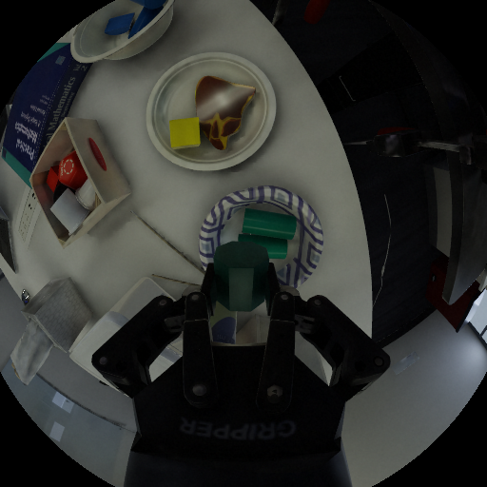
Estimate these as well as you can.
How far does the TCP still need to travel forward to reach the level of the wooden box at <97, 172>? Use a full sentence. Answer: The forward distance from the fingertips along the gripper's axis to the wooden box at <97, 172> is 5.7 cm.
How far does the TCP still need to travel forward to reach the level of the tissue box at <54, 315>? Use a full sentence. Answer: The forward distance from the fingertips along the gripper's axis to the tissue box at <54, 315> is 1.5 cm.
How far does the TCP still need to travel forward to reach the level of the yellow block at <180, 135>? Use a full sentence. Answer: The forward distance from the fingertips along the gripper's axis to the yellow block at <180, 135> is 6.7 cm.
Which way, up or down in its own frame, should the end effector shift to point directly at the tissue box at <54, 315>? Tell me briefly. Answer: Go down.
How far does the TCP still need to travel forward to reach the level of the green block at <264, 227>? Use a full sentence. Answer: The forward distance from the fingertips along the gripper's axis to the green block at <264, 227> is 7.1 cm.
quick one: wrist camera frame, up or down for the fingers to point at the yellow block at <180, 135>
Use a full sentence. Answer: For pointing at the yellow block at <180, 135>, the required shift in the wrist image is up.
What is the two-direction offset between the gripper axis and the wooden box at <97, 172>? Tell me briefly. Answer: Shift 16.6 cm to the left and 8.8 cm up.
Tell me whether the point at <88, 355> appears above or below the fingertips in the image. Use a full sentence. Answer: In the image, the point at <88, 355> is below the fingertips.
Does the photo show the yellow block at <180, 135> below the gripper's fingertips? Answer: No.
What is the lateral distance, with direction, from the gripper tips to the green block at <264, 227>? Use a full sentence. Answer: To line the gripper up with the green block at <264, 227>, it needs to move 2.6 cm to the right.
